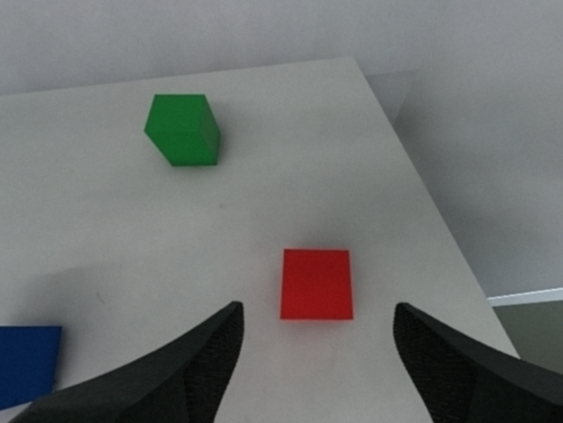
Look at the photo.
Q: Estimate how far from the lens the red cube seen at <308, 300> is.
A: roughly 5.6 in
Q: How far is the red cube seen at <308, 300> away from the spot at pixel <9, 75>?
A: roughly 17.1 in
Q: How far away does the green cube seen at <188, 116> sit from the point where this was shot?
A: roughly 9.2 in
